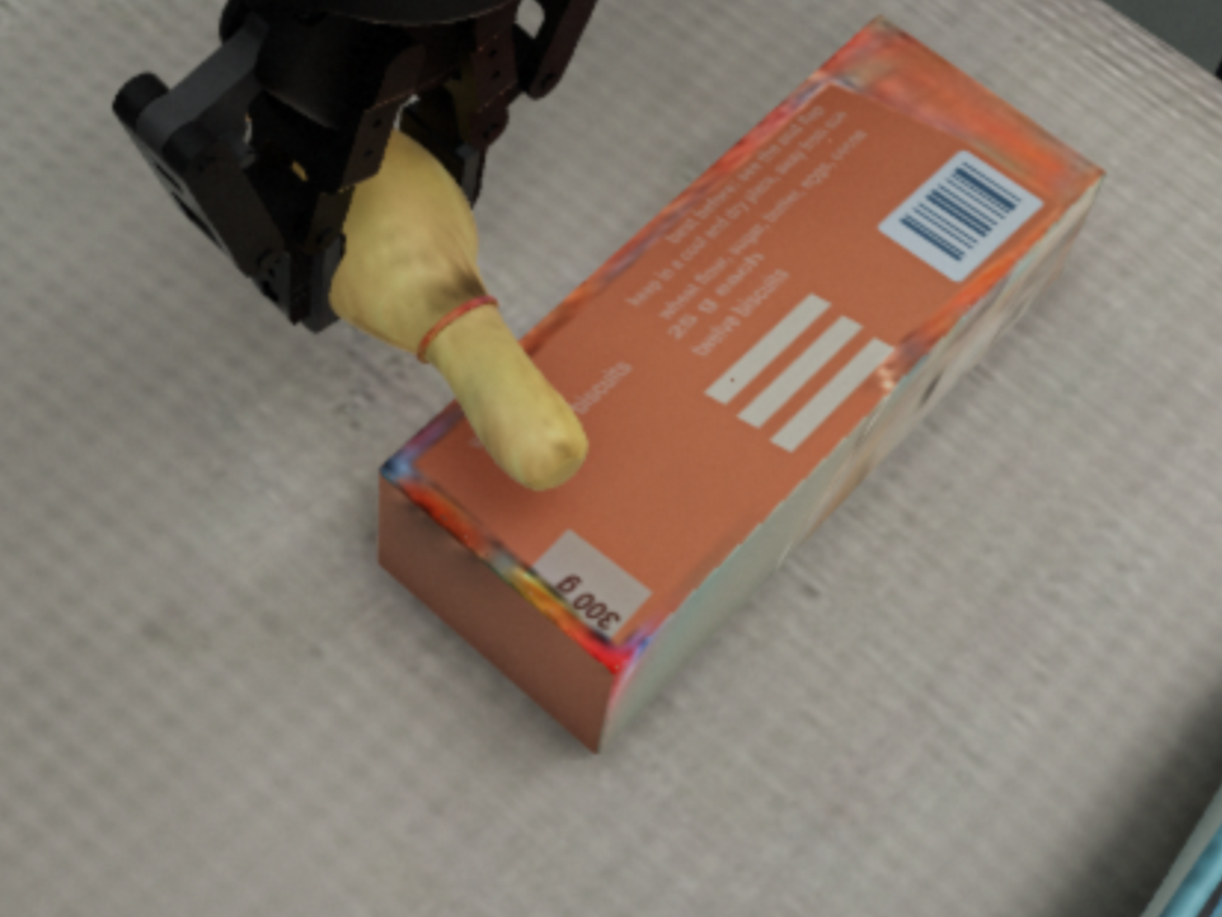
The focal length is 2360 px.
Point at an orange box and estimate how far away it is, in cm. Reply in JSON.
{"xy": [969, 211], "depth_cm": 67.7}
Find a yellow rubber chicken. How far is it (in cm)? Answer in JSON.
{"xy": [528, 427], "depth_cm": 55.4}
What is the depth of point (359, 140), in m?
0.52
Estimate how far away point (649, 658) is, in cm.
60.9
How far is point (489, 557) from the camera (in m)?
0.60
